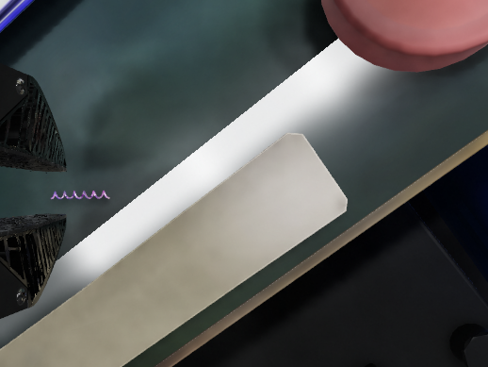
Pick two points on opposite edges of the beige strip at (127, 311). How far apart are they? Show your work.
True size ≈ 4.0 cm
Edge pixels: (101, 274), (151, 345)
Size in pixels = √((151 − 101)² + (345 − 274)²) = 87 px
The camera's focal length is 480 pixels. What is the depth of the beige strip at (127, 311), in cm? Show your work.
Distance = focal length × true size ÷ size in pixels = 480 × 4.0 ÷ 87 = 22.1 cm
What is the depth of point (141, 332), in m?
0.22
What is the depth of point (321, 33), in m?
0.21
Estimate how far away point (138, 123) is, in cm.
22.0
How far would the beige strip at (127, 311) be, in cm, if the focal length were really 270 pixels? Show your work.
Distance = focal length × true size ÷ size in pixels = 270 × 4.0 ÷ 87 = 12.4 cm
